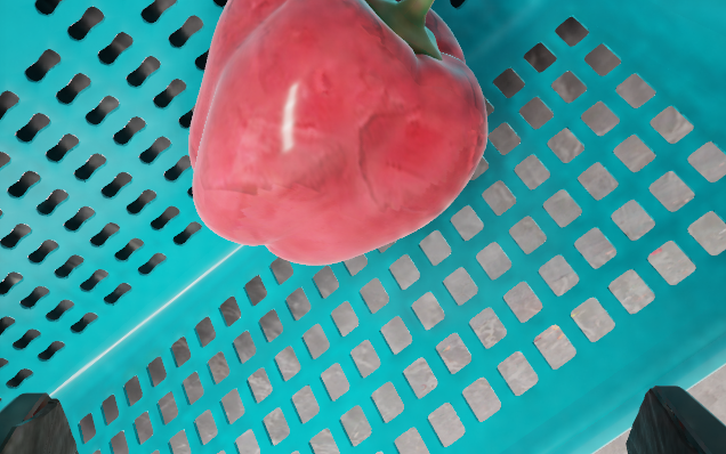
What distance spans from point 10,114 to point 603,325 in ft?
0.818

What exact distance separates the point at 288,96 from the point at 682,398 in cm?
8.7

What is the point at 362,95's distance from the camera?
14.5cm

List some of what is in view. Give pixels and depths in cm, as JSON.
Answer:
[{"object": "teal plastic basket", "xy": [610, 403], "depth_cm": 15.8}, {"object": "red bell pepper", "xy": [376, 161], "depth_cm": 15.7}]

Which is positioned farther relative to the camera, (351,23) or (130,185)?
(130,185)

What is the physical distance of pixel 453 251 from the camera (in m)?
0.192

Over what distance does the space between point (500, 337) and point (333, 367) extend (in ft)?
0.236

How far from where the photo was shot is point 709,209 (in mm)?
162

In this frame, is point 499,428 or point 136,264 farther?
point 136,264

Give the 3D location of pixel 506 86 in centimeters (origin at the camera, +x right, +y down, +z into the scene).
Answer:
(4.4, -4.4, 23.0)

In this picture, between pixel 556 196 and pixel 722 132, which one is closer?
pixel 722 132

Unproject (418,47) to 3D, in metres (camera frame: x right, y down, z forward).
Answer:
(0.012, -0.039, 0.161)

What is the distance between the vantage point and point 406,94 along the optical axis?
15.1 cm

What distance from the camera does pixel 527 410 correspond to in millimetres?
167

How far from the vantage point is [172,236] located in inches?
8.71

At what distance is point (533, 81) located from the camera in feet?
0.650

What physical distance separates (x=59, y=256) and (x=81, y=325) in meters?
0.034

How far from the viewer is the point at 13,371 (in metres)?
0.235
